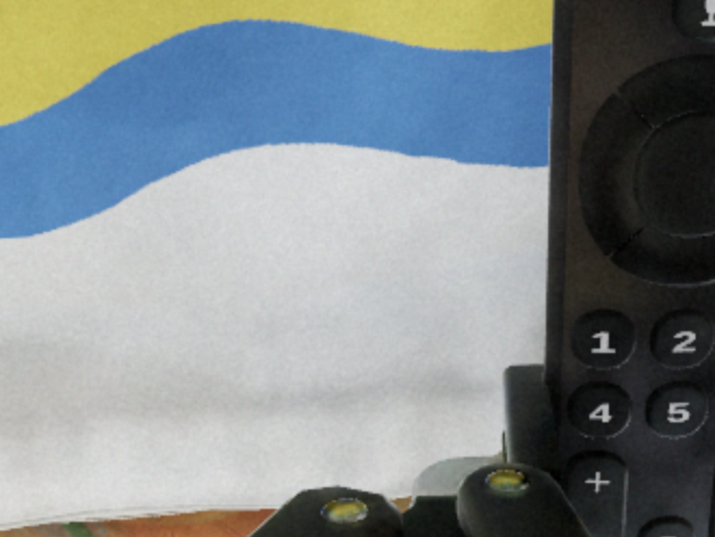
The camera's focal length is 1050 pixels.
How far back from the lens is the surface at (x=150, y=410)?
22.0 centimetres.
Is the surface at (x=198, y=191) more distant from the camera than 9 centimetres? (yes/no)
Yes.
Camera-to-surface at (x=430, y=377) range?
21.3 centimetres.
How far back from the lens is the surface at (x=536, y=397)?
14.5 centimetres.
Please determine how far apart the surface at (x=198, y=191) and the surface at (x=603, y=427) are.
9.6 centimetres.
